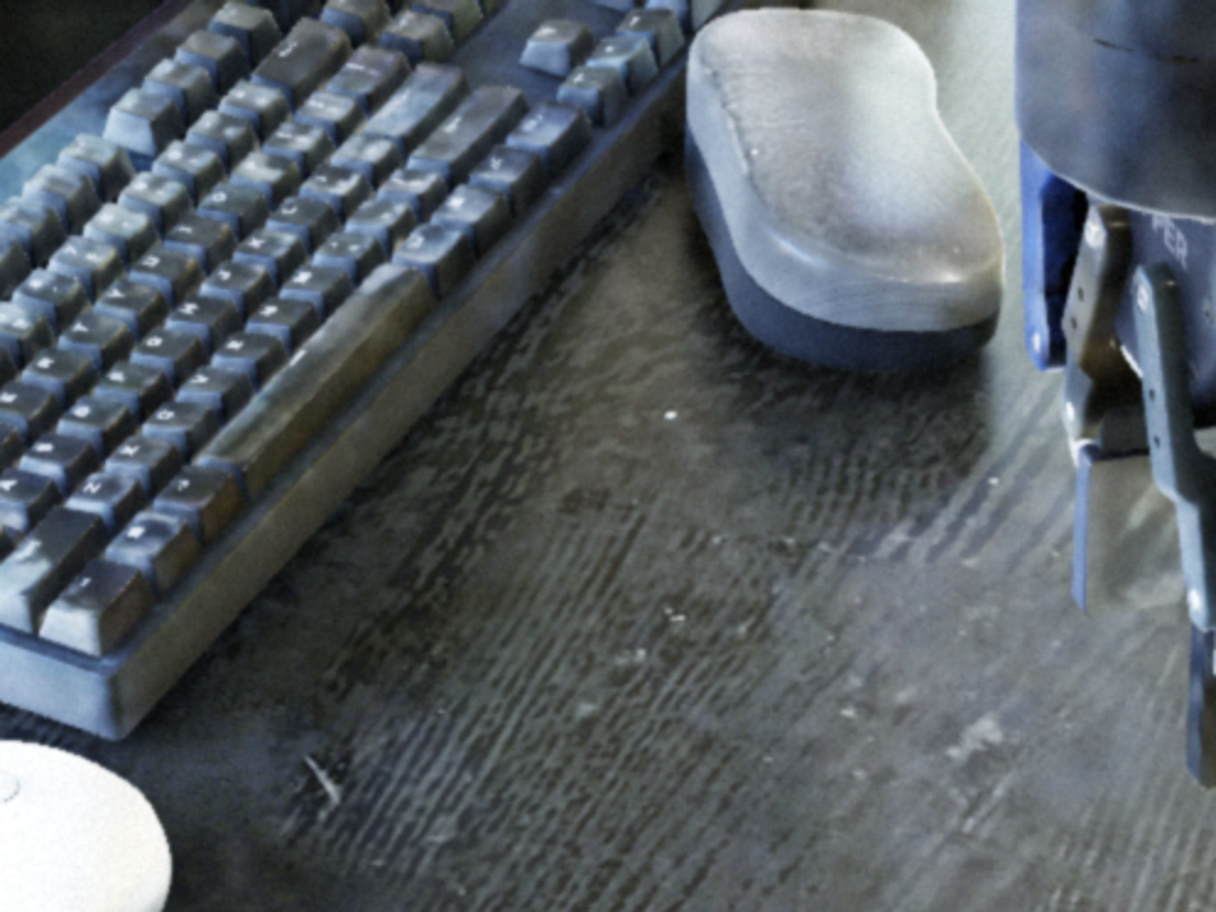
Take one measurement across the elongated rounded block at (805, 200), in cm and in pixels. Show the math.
Physical span ~ 7.5 cm
Opposite edges: (708, 237), (955, 145)
Apparent span = sqrt((955 - 708)**2 + (237 - 145)**2) = 264 px
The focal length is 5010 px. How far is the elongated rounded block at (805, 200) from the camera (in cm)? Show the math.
Distance from the camera = focal length * physical span / apparent span = 5010 * 7.5 / 264 = 142.3 cm
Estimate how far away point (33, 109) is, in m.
1.296
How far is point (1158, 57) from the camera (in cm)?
87.6
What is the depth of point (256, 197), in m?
1.380
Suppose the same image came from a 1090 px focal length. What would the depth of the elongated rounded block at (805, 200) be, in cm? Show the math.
Distance from the camera = focal length * physical span / apparent span = 1090 * 7.5 / 264 = 31.0 cm
